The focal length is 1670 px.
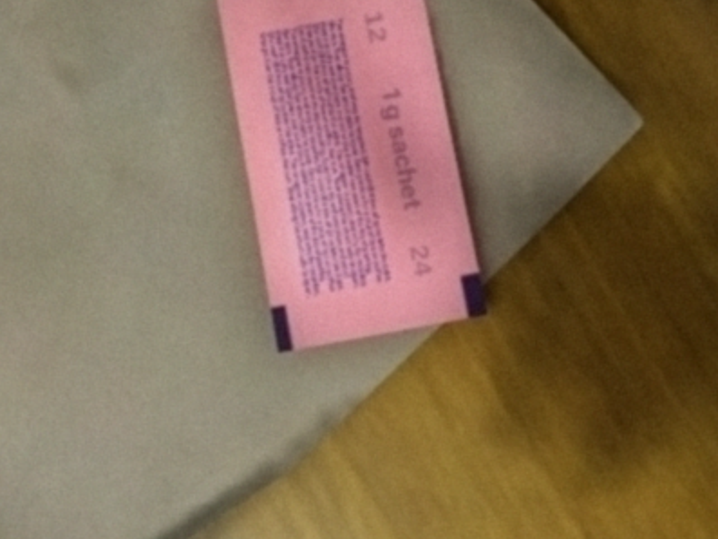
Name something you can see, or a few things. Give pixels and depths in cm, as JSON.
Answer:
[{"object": "pink rectangle", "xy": [364, 131], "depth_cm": 27.6}]

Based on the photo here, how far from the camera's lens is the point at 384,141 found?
27.6 cm

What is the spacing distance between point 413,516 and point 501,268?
0.044 m

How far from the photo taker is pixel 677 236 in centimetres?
27.7

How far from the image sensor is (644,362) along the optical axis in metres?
0.276

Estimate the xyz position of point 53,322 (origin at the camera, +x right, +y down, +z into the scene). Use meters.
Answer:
(-0.051, 0.009, 0.282)

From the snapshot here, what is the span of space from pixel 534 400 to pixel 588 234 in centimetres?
2.9

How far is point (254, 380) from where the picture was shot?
280 millimetres

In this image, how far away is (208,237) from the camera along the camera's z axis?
282 mm

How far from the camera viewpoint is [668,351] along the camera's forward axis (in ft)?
0.905

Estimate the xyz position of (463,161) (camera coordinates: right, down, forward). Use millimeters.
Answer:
(18, -18, 279)

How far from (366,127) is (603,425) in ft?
0.207

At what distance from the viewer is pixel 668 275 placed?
0.277m

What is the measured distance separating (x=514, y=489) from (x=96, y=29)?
4.04 inches

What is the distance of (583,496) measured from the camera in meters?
0.276
